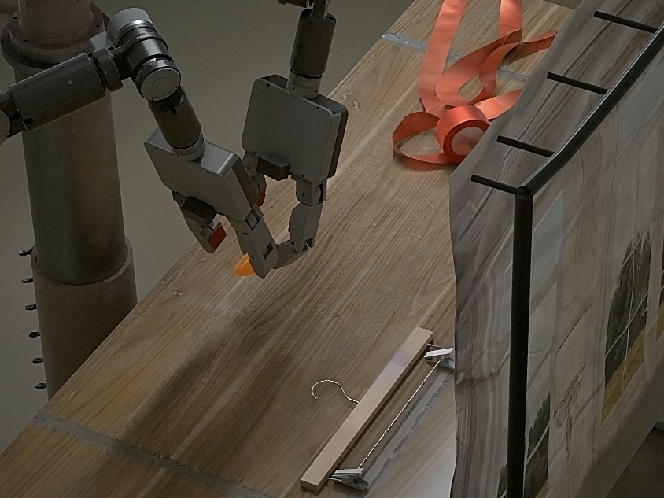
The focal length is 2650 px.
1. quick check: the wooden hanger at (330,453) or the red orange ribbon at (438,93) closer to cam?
wooden hanger
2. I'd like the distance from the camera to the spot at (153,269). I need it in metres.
5.35
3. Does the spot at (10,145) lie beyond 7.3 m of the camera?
no
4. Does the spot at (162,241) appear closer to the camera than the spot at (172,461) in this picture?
no
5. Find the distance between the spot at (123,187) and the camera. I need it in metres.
5.56
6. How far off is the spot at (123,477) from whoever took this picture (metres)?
3.67
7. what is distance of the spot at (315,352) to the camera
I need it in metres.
3.86
